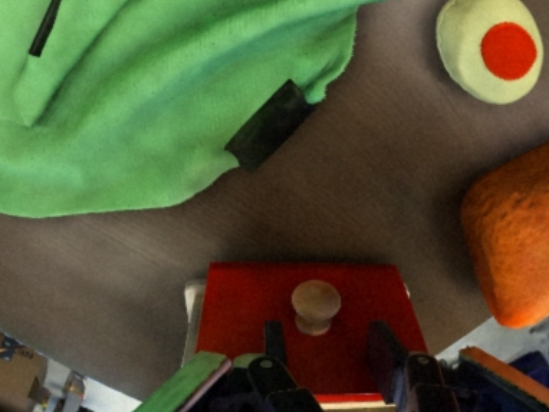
depth at the green cloth located at (177, 16) ... 6.3 in
the yellow plush located at (506, 56) depth (from camera) ... 5.6 in
farther of the point at (134, 22) and the point at (283, 295) ... The point at (283, 295)
viewer distance to the point at (121, 181) ... 7.8 in
range to the point at (130, 240) ... 8.8 in
the point at (368, 92) z distance from camera ... 7.3 in
the point at (108, 368) vs the point at (431, 254) closest ... The point at (431, 254)
